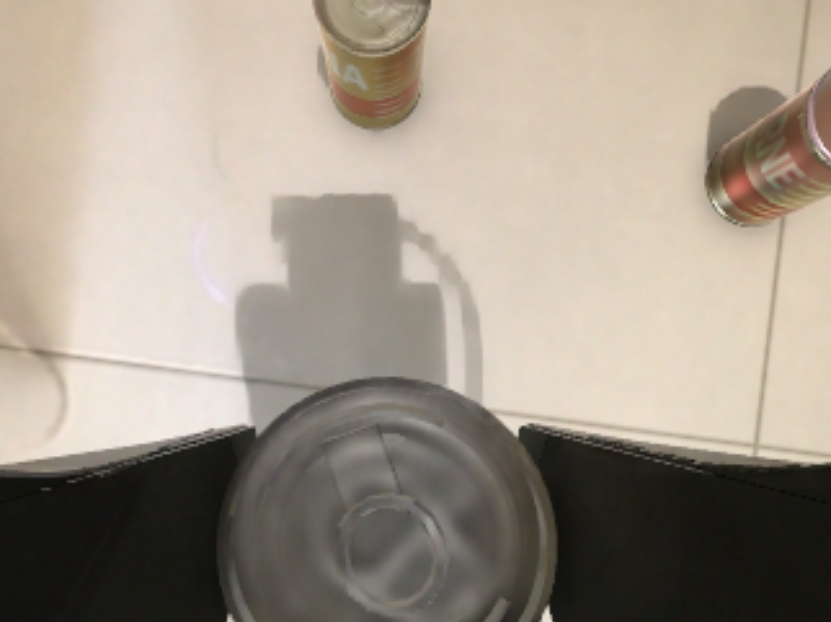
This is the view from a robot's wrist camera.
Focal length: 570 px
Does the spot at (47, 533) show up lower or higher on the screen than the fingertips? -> Lower.
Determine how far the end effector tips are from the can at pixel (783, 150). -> 0.27 meters.
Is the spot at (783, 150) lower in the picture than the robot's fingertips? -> No.
